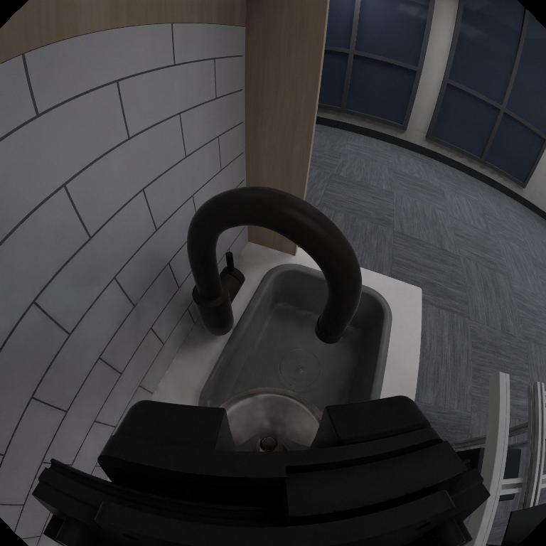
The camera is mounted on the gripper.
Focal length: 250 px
How far back from the spot at pixel (315, 33) is the tap lever located at (229, 260) along the optical axis? Answer in mm. Number only.
113
How far back from the spot at pixel (285, 419) is the spot at pixel (408, 392) along the optical axis? Answer in mm. Number only.
94
How far back from the spot at pixel (149, 360) is the spot at pixel (499, 271) along the optical axis? Answer in mm. Number only.
1051
